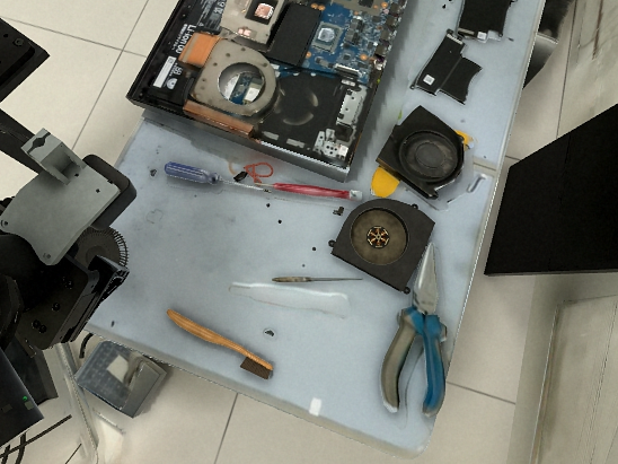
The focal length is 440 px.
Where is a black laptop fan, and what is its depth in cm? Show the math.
Pixel: (389, 257)
Edges: (348, 215), (421, 255)
Apparent size = sqrt((421 - 348)**2 + (255 - 215)**2) = 83 px
True size ~ 8.6 cm
Distance from the camera = focal length * true size / apparent size = 440 * 8.6 / 83 = 45.6 cm
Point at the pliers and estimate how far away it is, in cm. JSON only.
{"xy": [427, 325], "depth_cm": 43.6}
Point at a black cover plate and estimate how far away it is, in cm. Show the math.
Pixel: (477, 18)
Edges: (463, 4), (506, 22)
Apparent size = sqrt((506 - 463)**2 + (22 - 4)**2) = 47 px
True size ~ 5.7 cm
Distance from the camera = focal length * true size / apparent size = 440 * 5.7 / 47 = 53.4 cm
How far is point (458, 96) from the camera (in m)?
0.526
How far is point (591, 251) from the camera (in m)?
0.523
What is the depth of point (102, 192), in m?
0.311
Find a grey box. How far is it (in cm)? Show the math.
Pixel: (122, 368)
Edges: (89, 355), (151, 396)
Apparent size = sqrt((151 - 89)**2 + (396 - 355)**2) = 74 px
True size ~ 10.9 cm
Distance from the camera = focal length * true size / apparent size = 440 * 10.9 / 74 = 64.8 cm
